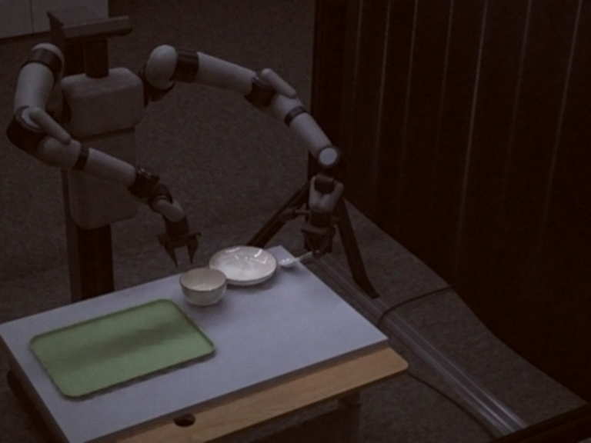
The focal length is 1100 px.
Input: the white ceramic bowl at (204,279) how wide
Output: Probably around 11 cm.
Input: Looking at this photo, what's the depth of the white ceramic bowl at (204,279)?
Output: It's 279 cm away.
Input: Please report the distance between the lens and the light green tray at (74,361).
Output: The depth is 251 cm.
